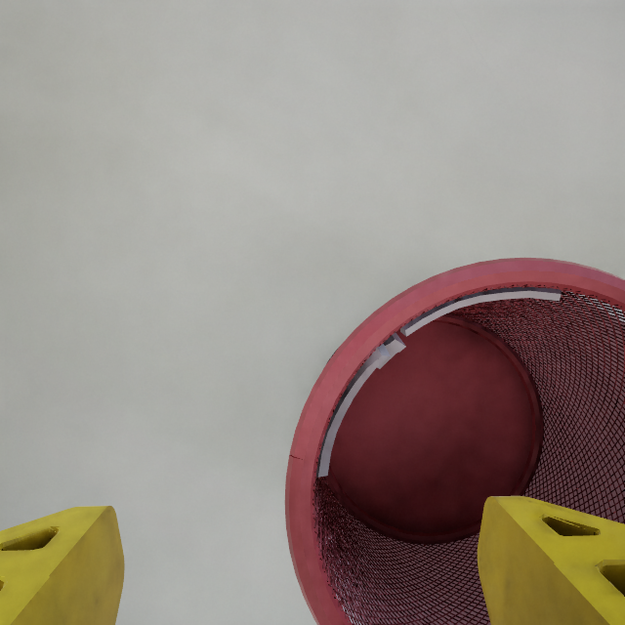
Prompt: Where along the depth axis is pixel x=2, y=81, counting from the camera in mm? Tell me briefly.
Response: 219 mm, roughly.

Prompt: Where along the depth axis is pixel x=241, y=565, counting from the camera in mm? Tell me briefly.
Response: 217 mm, roughly.

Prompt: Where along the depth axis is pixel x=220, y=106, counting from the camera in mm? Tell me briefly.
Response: 221 mm, roughly.

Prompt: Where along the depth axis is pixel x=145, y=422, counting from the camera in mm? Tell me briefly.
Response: 217 mm, roughly.

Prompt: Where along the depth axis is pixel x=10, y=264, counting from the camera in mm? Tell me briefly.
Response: 218 mm, roughly.

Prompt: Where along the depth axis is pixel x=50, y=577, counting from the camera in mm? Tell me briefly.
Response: 69 mm, roughly.

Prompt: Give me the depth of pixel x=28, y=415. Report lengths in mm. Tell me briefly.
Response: Looks like 216 mm.

